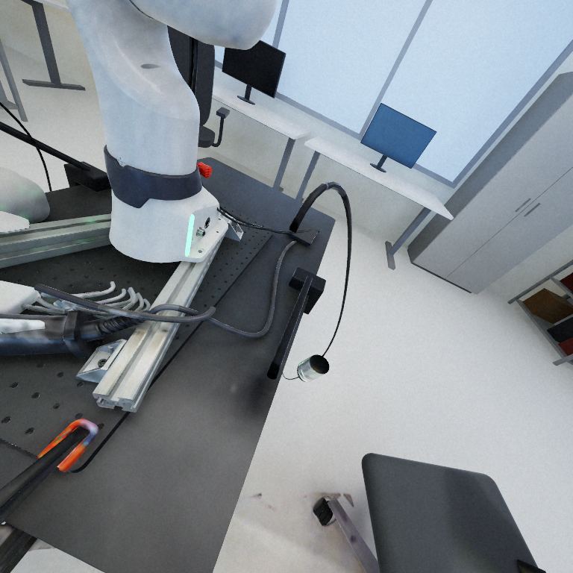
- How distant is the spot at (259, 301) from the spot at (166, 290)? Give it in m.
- roughly 0.180m
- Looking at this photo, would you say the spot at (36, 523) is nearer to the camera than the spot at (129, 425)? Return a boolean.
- true
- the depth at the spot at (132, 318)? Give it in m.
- roughly 0.280m
